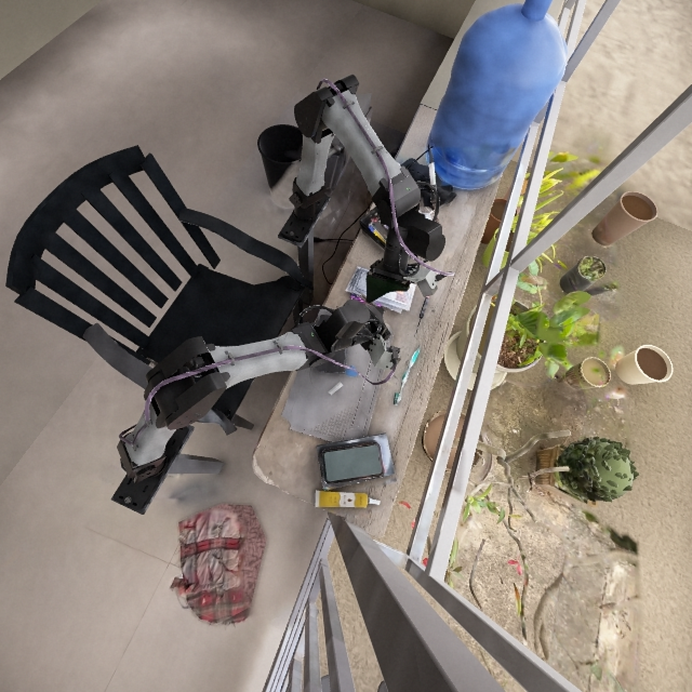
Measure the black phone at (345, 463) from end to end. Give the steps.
True span: about 14.7 cm
Edge pixels: (322, 467), (382, 458)
Span in the image = sqrt((382 - 322)^2 + (467 - 458)^2) = 61 px
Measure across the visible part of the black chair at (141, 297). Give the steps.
True span: about 48.8 cm
Edge pixels: (99, 354), (204, 213)
Span in the image = sqrt((204 - 99)^2 + (354 - 213)^2) = 176 px
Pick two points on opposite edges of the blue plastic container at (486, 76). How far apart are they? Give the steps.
True span: about 27.4 cm
Edge pixels: (453, 62), (537, 115)
Span in the image = sqrt((537 - 453)^2 + (115 - 62)^2) = 99 px
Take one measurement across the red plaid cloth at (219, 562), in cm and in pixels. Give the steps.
True span: about 28.0 cm
Edge pixels: (180, 557), (259, 568)
Span in the image = sqrt((259 - 180)^2 + (568 - 557)^2) = 80 px
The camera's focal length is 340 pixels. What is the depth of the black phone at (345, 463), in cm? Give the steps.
Depth = focal length * true span / span in the image = 340 * 14.7 / 61 = 81.9 cm
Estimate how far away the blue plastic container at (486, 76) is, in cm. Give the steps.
Depth = focal length * true span / span in the image = 340 * 27.4 / 99 = 94.1 cm
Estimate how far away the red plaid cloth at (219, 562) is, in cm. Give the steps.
Depth = focal length * true span / span in the image = 340 * 28.0 / 80 = 119.0 cm
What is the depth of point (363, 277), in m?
1.011
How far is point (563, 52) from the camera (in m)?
0.875
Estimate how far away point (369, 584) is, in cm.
40.7
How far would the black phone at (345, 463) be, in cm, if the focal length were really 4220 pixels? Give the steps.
Depth = focal length * true span / span in the image = 4220 * 14.7 / 61 = 1017.0 cm
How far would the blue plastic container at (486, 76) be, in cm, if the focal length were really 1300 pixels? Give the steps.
Depth = focal length * true span / span in the image = 1300 * 27.4 / 99 = 359.8 cm
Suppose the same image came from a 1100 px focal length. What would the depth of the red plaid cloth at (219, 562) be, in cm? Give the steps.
Depth = focal length * true span / span in the image = 1100 * 28.0 / 80 = 385.0 cm
